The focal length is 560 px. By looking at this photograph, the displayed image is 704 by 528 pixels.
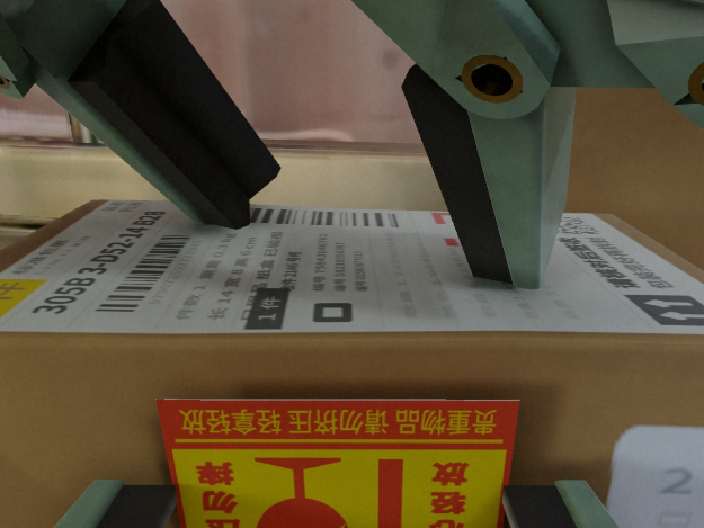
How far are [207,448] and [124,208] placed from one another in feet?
0.289

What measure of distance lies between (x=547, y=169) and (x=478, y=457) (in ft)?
0.135

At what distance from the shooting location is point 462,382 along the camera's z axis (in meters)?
0.083

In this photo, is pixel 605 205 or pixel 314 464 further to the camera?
pixel 605 205

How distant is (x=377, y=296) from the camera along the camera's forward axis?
0.318ft

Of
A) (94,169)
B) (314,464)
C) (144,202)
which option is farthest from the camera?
(94,169)

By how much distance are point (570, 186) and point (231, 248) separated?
18.3cm

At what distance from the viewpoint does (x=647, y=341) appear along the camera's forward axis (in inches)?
3.20

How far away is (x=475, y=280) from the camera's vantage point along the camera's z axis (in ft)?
0.341

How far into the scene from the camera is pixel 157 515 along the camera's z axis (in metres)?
0.074

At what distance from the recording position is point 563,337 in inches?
3.23

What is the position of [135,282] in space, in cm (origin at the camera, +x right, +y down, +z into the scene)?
(-3.9, 0.3, 10.3)

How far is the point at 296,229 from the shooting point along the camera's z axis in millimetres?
134

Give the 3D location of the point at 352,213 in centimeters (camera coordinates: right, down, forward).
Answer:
(0.0, -1.3, 14.9)

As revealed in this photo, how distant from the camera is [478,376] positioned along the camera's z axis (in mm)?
83

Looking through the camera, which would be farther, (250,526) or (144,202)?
(144,202)

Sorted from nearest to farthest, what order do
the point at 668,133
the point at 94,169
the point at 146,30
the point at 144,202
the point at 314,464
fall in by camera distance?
the point at 314,464 → the point at 146,30 → the point at 144,202 → the point at 668,133 → the point at 94,169

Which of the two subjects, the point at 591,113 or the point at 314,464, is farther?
the point at 591,113

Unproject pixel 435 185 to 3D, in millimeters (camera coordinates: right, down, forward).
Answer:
(56, -53, 378)

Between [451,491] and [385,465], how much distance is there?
1.1 cm

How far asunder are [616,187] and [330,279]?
190mm

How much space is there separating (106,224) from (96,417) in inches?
2.39

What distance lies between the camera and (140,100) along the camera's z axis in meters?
0.106
